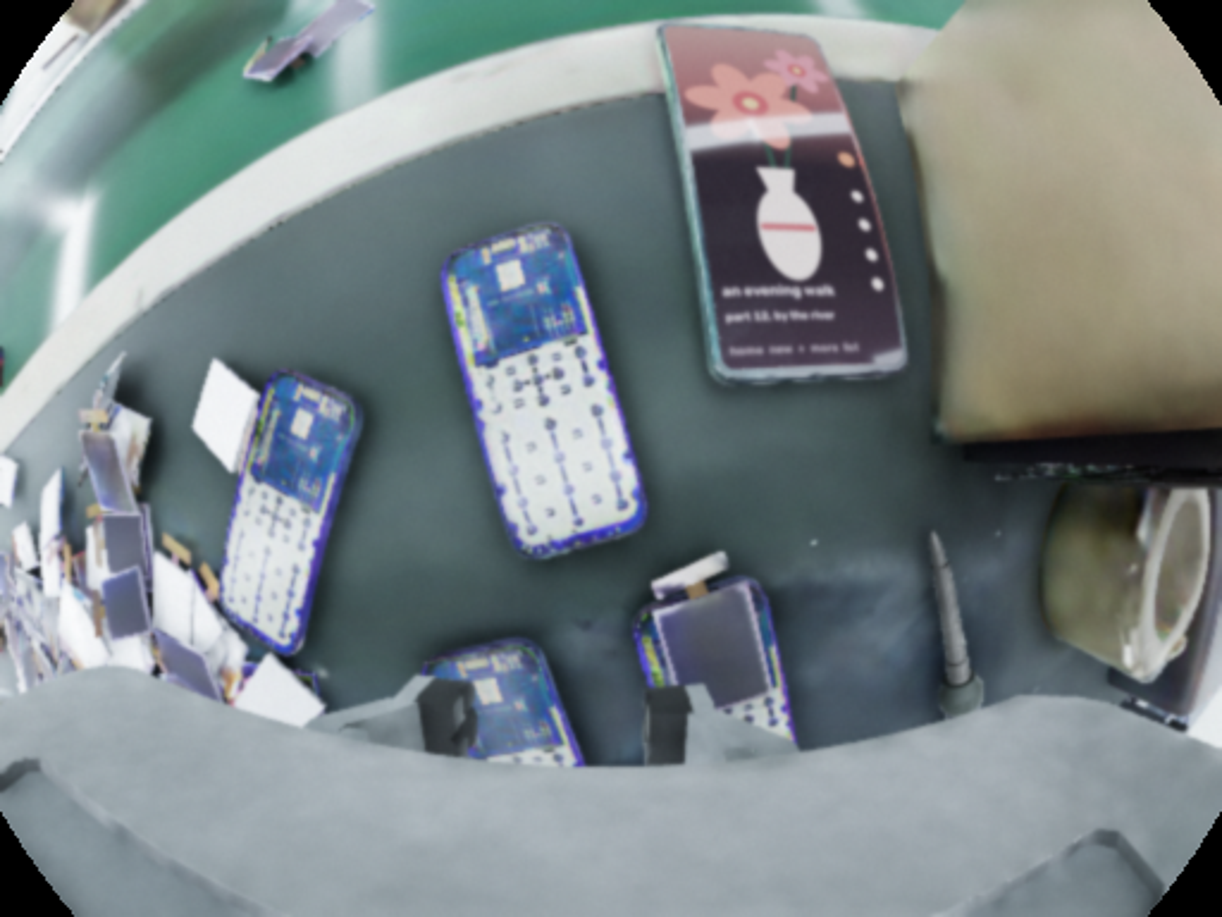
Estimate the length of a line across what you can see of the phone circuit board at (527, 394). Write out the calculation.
True size ≈ 4.9 cm
Endpoints: (472, 410), (610, 371)
Size in pixels = √((610 - 472)² + (410 - 371)²) = 143 px
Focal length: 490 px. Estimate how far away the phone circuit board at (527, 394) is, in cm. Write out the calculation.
Depth = focal length × true size / size in pixels = 490 × 4.9 / 143 = 16.8 cm
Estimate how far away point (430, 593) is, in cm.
16.9
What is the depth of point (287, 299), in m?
0.169
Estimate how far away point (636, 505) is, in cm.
16.0
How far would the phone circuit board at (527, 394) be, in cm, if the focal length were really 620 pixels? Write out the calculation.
Depth = focal length × true size / size in pixels = 620 × 4.9 / 143 = 21.2 cm
